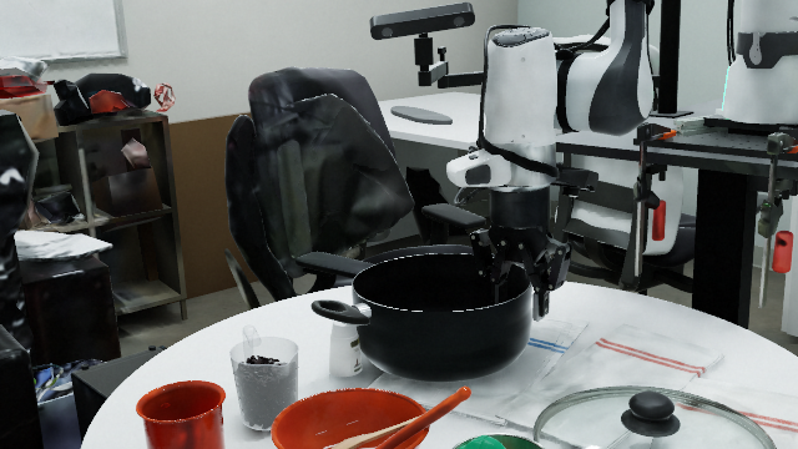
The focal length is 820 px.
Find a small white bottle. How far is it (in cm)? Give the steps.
Location: (346, 344)
Edges: (345, 335), (345, 376)
Size in the image = 376 - 335 = 41 px
Physical size ≈ 5.5 cm
Depth = focal length × physical size / size in the image = 820 × 5.5 / 41 = 110.0 cm
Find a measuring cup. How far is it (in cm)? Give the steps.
Location: (272, 388)
Edges: (262, 430), (264, 336)
Size in the image = √((264 - 262)² + (430 - 336)²) = 94 px
Physical size ≈ 11.3 cm
Depth = focal length × physical size / size in the image = 820 × 11.3 / 94 = 98.6 cm
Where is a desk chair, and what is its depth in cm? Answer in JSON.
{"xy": [296, 183], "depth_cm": 218.5}
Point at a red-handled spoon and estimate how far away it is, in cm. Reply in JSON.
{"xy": [444, 410], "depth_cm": 81.6}
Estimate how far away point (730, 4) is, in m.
1.47
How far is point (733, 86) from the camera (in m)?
1.34
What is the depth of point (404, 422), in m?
0.85
